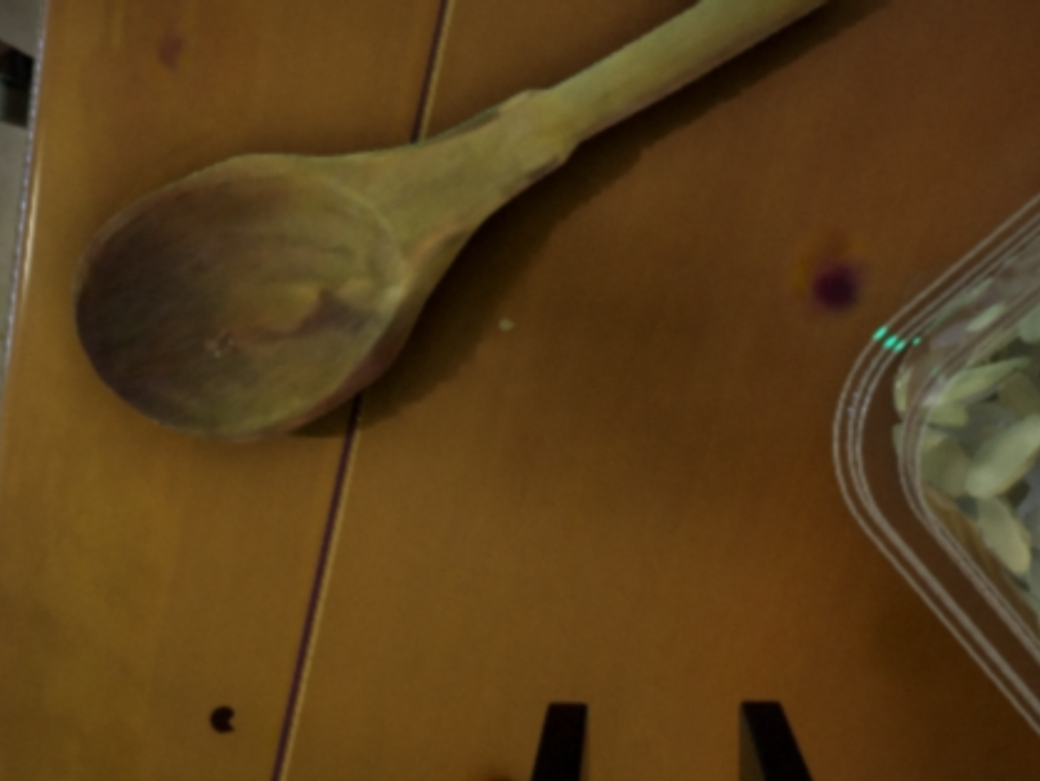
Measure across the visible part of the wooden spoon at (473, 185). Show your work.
Actual span ≈ 15.8 cm
Edges: (97, 374), (743, 51)
Apparent span = √((743 - 97)² + (374 - 51)²) = 722 px
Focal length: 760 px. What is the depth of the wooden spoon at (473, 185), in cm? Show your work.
Depth = focal length × actual span / apparent span = 760 × 15.8 / 722 = 16.6 cm
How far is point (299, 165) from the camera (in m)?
0.16
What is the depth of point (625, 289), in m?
0.18
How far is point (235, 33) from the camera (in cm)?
16.6
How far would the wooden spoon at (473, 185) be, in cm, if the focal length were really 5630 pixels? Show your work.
Depth = focal length × actual span / apparent span = 5630 × 15.8 / 722 = 123.2 cm
